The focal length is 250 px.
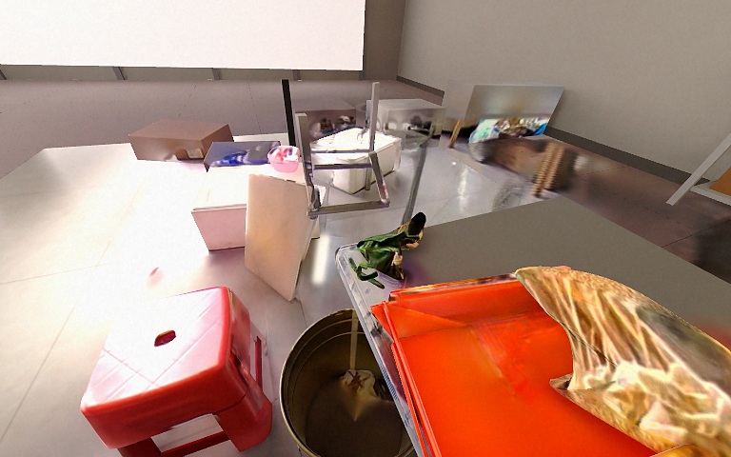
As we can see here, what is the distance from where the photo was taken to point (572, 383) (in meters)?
0.27

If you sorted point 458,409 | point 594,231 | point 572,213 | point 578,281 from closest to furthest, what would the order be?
point 458,409, point 578,281, point 594,231, point 572,213

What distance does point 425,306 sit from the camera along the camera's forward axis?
34.1 cm

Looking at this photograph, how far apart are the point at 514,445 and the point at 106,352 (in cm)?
71.4

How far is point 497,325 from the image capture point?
37.4cm

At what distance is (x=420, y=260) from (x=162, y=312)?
59.4 cm

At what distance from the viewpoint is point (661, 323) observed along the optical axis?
0.833 ft

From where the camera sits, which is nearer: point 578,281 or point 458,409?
point 458,409

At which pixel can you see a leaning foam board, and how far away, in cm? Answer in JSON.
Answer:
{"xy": [281, 201], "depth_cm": 98.5}

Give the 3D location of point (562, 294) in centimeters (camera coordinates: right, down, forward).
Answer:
(23.5, 7.9, 30.3)

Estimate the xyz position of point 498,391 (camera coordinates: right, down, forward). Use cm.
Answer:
(15.9, 19.6, 30.4)

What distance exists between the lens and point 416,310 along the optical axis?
34.0 cm

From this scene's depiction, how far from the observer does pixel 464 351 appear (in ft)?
1.11

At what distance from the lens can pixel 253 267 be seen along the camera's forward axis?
1.10 m

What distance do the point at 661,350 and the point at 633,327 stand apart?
25mm

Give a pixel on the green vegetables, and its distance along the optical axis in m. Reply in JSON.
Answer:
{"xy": [376, 251], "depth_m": 0.447}

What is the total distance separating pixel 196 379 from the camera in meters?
0.49

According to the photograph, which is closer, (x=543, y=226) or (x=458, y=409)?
(x=458, y=409)

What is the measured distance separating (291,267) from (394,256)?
0.67 m

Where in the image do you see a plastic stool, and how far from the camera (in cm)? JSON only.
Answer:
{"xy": [198, 371], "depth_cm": 49.3}
